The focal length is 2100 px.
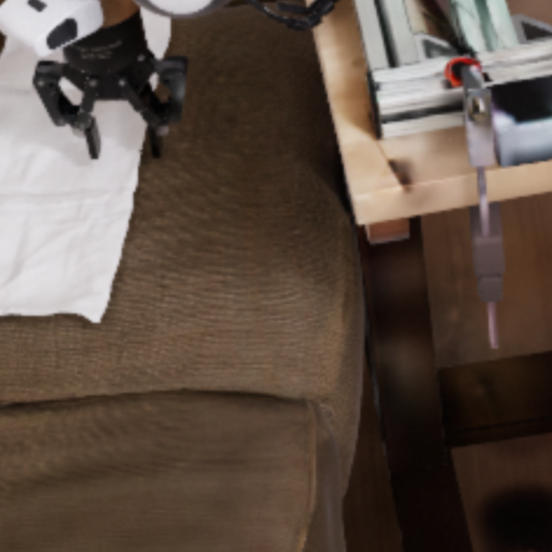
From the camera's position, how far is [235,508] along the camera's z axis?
5.423ft

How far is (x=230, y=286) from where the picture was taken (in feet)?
6.00

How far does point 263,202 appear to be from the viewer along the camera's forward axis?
188.9 cm

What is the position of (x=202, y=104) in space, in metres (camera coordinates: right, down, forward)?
(-0.070, -0.164, 2.000)

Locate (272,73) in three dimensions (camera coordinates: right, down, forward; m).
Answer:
(-0.003, -0.195, 2.026)

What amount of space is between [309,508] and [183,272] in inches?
11.37

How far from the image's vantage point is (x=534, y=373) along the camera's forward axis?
2.23 m

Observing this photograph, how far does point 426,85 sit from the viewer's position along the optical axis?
1.56m

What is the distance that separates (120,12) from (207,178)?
21.0 centimetres

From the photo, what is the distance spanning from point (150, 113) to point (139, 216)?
9.5cm

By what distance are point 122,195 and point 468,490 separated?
578mm

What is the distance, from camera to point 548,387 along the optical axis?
221.9cm

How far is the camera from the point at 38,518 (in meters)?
1.68

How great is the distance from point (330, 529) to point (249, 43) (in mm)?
569

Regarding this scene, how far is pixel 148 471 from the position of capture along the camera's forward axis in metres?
1.70

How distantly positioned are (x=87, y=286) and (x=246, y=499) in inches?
11.28

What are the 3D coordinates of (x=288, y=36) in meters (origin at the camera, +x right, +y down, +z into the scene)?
(0.013, -0.237, 2.079)

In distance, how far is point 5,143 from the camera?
1.99 m
